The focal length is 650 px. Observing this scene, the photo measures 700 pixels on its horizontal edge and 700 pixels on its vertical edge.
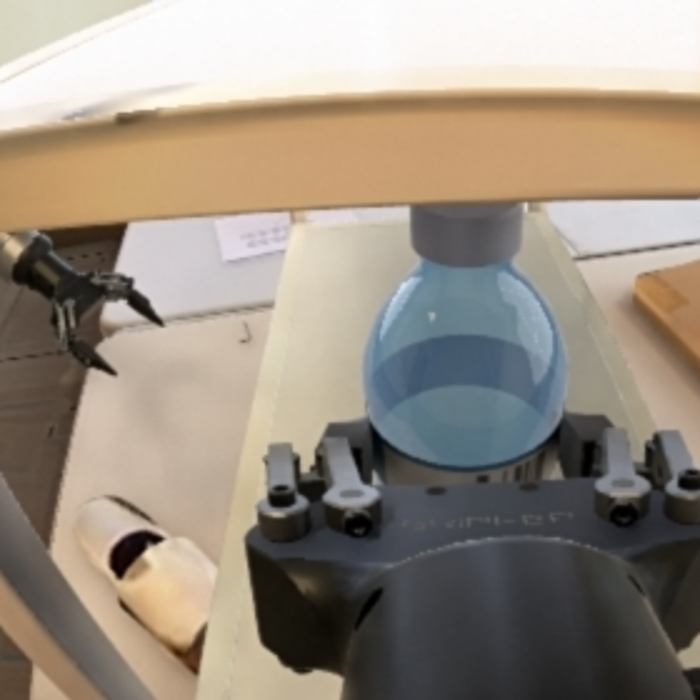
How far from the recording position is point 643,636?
2.64 inches

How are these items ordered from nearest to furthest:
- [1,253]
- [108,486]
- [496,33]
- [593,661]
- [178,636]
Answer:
[593,661] < [496,33] < [178,636] < [1,253] < [108,486]

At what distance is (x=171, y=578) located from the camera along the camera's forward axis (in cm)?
61.9

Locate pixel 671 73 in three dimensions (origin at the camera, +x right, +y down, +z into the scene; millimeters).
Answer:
(47, -40, 81)

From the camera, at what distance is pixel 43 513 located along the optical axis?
1746mm

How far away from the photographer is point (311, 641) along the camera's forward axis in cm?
10.7

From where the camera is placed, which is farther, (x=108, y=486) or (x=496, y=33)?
(x=108, y=486)

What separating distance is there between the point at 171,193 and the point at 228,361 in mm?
939

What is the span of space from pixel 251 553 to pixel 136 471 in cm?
77.0

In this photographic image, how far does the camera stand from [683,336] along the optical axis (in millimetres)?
895

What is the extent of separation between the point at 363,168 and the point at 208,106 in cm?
2.2

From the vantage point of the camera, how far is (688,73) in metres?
0.082

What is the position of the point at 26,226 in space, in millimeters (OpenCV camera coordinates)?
(-49, -17, 89)

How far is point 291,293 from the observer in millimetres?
530

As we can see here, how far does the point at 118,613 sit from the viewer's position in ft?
2.136

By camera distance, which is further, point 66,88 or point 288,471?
point 288,471
